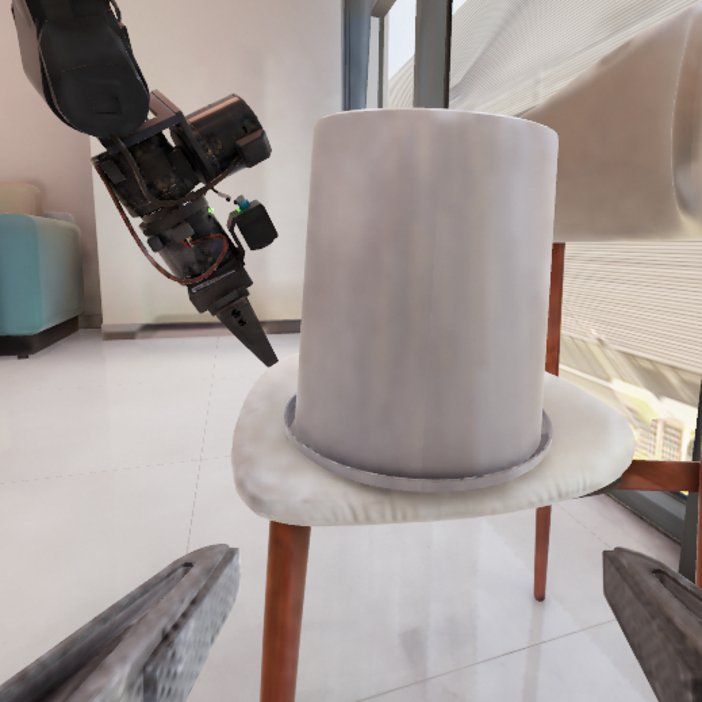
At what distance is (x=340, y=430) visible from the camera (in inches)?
13.13

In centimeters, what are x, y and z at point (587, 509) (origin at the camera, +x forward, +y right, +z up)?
(105.9, 55.5, -36.2)

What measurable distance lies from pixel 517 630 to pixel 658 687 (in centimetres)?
81.0

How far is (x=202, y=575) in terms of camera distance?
85 mm

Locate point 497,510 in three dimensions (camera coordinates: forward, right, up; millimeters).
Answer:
(334, 107, -112)

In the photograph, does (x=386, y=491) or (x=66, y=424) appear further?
(x=66, y=424)

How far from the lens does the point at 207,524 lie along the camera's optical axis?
41.93 inches

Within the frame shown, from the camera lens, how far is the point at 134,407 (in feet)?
5.827

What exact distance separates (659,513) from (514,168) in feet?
3.256

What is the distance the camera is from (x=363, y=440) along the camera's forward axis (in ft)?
1.062

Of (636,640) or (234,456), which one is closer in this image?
(636,640)

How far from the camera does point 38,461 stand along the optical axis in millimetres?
1376

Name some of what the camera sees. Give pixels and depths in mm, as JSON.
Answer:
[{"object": "white chair", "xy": [678, 106], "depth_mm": 259}, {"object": "grey trash bin", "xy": [433, 395], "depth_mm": 302}]

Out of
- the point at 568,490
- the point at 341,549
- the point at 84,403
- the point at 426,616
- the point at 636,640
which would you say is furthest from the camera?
the point at 84,403

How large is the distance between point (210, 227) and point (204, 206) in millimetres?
18

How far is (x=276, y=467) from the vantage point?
1.140ft

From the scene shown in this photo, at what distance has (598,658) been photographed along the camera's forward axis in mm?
689

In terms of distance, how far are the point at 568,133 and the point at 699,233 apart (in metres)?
0.287
